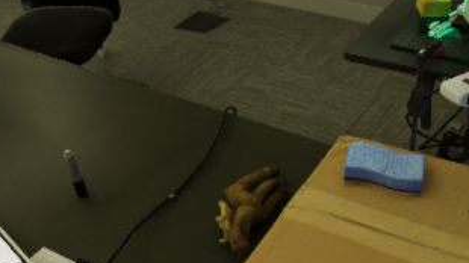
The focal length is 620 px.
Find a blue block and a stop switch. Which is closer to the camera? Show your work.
Blue block: at (366, 162), depth ≈ 85.1 cm
Stop switch: at (436, 3), depth ≈ 132.3 cm
Comparison: 85.1 < 132.3
Answer: blue block
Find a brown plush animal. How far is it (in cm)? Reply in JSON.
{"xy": [242, 198], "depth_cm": 114.9}
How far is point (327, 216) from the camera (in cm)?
80.1
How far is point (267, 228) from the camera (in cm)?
116.9
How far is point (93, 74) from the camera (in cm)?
167.6
